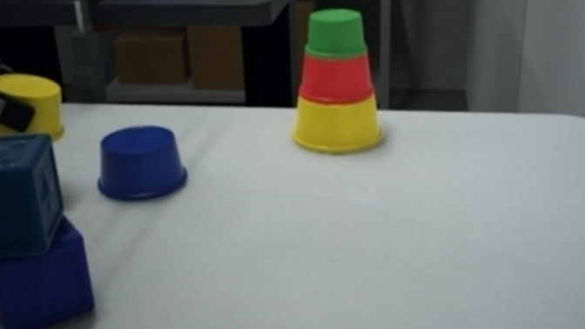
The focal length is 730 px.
Who is nearer to the camera, the point at 233,89 or the point at 522,9?
Answer: It's the point at 522,9.
How far from the camera would you say the red cup @ 334,84 is (m)?
Answer: I'd estimate 0.652 m.
Of the blue block @ 10,281 and the large yellow cup @ 318,124, which sits deeper in the scene?
Answer: The large yellow cup, by depth.
